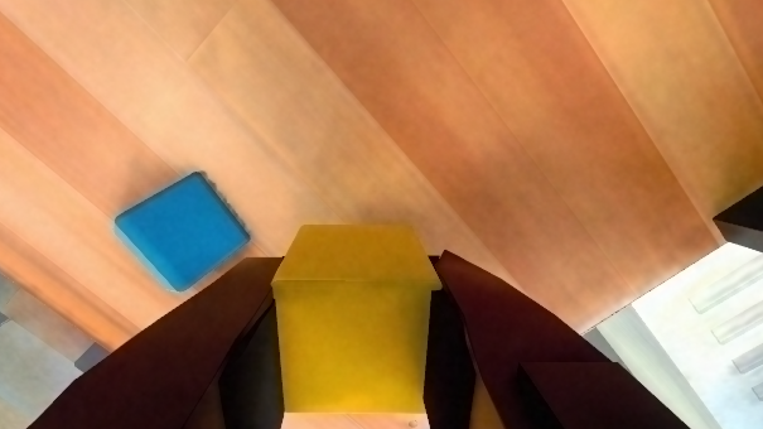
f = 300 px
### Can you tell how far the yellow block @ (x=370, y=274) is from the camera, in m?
0.053 m

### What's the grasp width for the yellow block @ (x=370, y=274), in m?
0.026 m

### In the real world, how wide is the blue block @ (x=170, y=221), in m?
0.033 m

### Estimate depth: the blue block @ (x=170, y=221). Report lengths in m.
0.092 m

